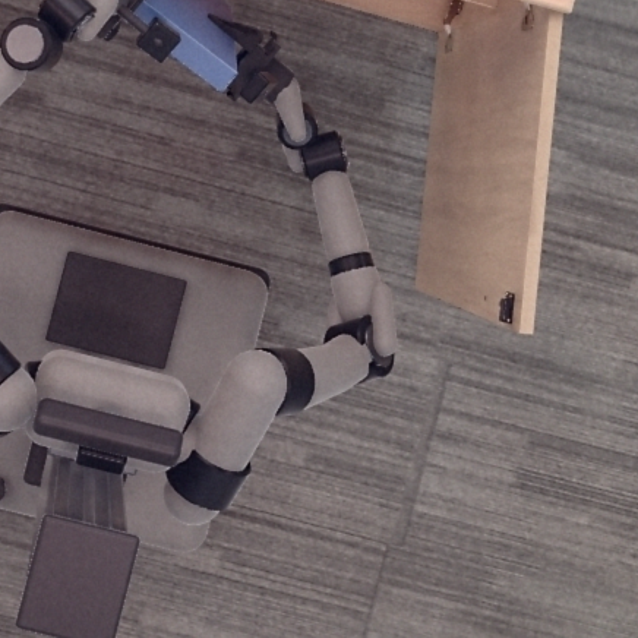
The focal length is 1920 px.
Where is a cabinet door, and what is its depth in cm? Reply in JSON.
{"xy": [507, 53], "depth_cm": 271.8}
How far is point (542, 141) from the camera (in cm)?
248.1
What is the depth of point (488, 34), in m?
2.865
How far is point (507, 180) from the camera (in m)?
2.640
